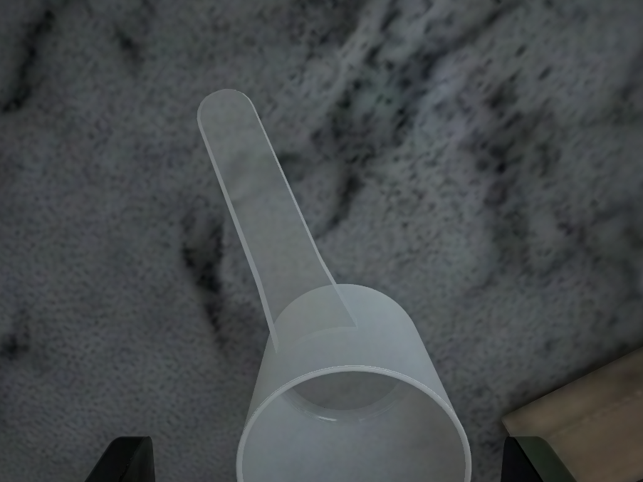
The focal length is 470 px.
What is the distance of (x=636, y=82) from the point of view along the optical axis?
0.120 m

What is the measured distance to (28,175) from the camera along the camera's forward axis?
12.6 cm

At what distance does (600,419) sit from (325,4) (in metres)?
0.129

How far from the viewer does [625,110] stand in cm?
12.1

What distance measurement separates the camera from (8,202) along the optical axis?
128mm

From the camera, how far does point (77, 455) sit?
0.484 ft

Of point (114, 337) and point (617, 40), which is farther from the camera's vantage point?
point (114, 337)

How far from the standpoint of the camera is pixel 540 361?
5.48 inches

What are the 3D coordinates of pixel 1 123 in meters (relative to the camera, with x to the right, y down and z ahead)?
(-0.084, -0.031, 0.122)

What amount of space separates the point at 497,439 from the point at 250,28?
13.8 centimetres

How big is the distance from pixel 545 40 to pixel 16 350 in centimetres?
17.0

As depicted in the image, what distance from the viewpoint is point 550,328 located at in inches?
5.38

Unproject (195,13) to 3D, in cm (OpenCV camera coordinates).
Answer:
(-3.1, -5.7, 11.6)

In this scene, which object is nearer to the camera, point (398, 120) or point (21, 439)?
point (398, 120)

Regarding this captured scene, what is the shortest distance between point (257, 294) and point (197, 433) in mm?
49

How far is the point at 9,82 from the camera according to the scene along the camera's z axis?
120 millimetres
